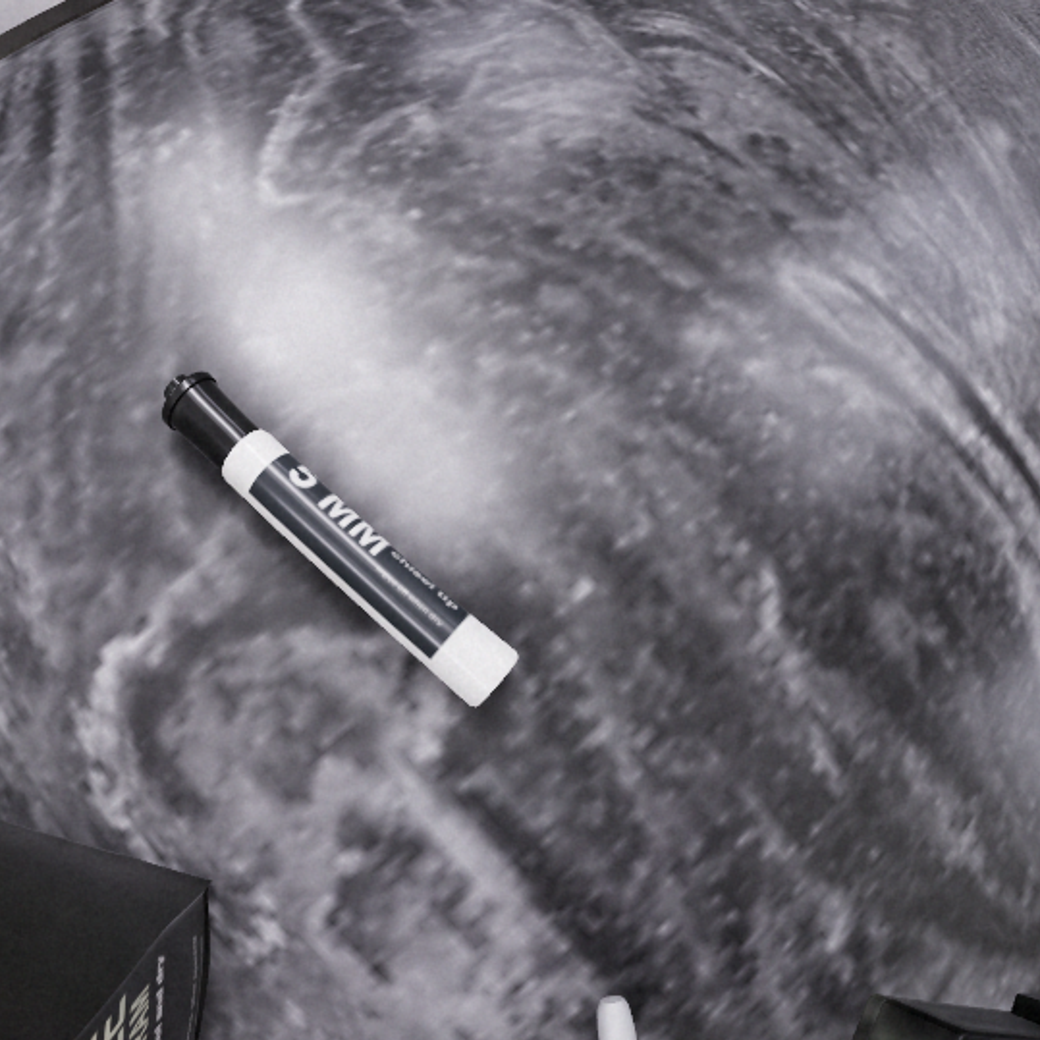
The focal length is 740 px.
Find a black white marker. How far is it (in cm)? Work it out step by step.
Position in the image: (352, 547)
Edge pixels: (343, 591), (387, 542)
Size in the image = sqrt((387 - 343)**2 + (591 - 542)**2) = 66 px
Real size ~ 1.7 cm
Distance from the camera = focal length * real size / size in the image = 740 * 1.7 / 66 = 19.1 cm
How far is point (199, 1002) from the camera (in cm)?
15.6
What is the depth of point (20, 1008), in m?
0.071
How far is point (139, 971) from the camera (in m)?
0.112
